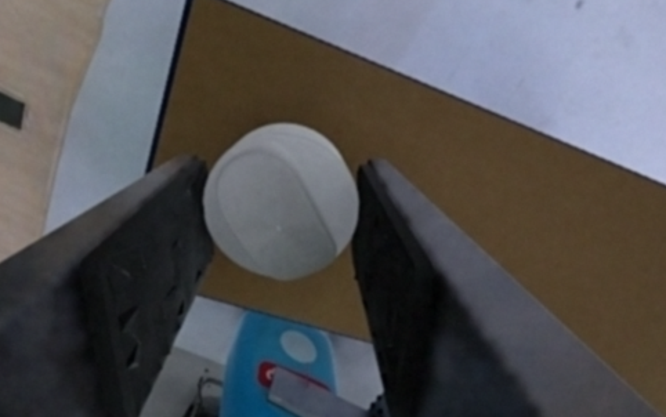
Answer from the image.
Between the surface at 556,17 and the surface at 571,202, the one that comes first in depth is the surface at 571,202.
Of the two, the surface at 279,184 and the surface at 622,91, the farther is the surface at 622,91.
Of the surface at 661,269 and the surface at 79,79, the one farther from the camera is the surface at 79,79.
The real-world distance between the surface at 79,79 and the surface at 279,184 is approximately 10.8 inches.
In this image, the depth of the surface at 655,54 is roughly 10.7 inches.
